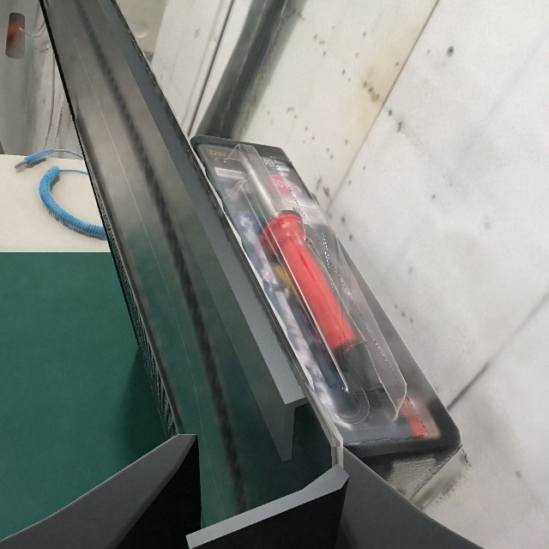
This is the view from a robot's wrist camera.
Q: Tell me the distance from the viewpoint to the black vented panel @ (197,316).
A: Approximately 8.1 cm.
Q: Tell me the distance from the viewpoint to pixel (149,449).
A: Approximately 45.5 cm.
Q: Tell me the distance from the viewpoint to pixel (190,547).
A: Approximately 3.5 cm.
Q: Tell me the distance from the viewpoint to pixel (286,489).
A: Approximately 5.7 cm.
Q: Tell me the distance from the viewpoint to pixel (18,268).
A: Approximately 53.8 cm.
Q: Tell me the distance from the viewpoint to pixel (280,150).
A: Approximately 55.4 cm.
